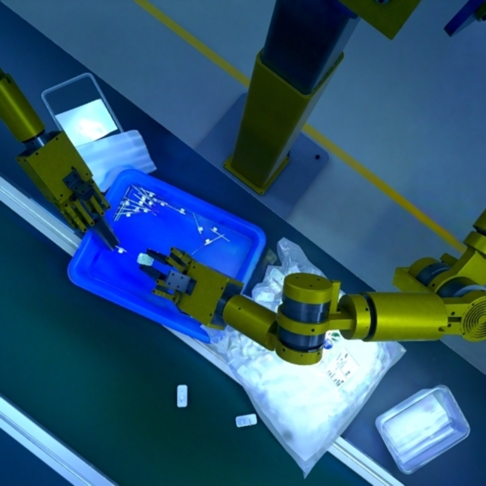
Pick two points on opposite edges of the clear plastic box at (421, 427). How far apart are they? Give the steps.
Real size ≈ 17.2 cm
Endpoints: (387, 449), (458, 405)
Apparent size = √((458 - 387)² + (449 - 405)²) = 84 px
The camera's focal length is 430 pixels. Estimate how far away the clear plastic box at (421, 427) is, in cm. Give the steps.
Distance from the camera = focal length · real size / apparent size = 430 · 17.2 / 84 = 88.0 cm
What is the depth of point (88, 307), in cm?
89.0
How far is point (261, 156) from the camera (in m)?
1.406
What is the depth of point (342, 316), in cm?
55.1
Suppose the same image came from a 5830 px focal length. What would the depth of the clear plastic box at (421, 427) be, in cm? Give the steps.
Distance from the camera = focal length · real size / apparent size = 5830 · 17.2 / 84 = 1193.8 cm
